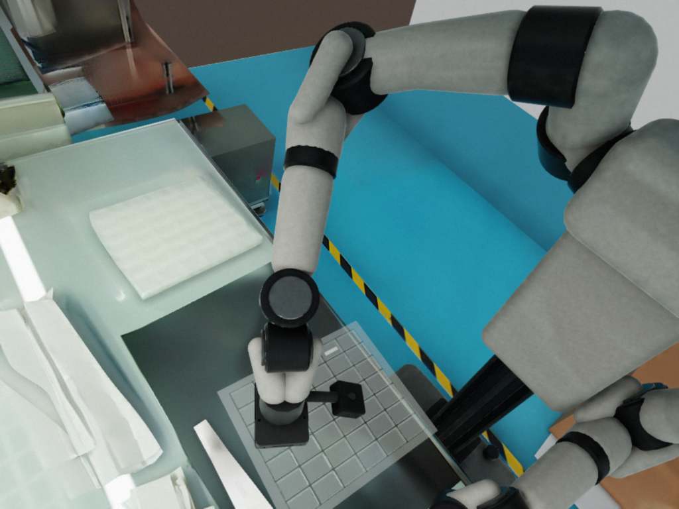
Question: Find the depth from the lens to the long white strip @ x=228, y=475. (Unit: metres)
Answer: 0.630 m.

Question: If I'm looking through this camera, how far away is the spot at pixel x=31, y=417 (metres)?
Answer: 0.632 m.

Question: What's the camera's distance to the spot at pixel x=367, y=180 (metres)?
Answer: 2.289 m.

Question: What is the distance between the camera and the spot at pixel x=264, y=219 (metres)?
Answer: 1.991 m.

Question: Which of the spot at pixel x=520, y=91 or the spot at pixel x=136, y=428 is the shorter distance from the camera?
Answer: The spot at pixel x=520, y=91.

